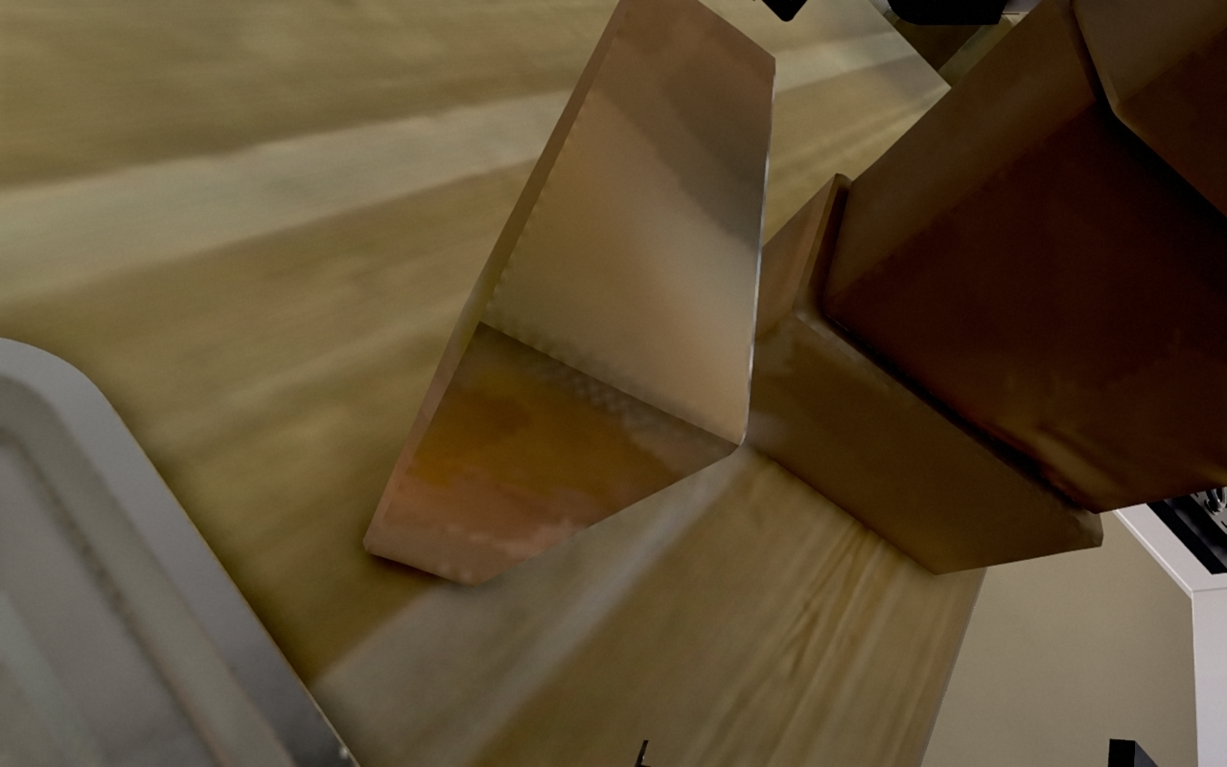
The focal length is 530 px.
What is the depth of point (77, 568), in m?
0.144
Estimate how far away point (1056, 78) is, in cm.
16.1
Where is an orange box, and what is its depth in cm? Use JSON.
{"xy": [596, 384], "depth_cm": 6.8}
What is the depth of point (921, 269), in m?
0.188
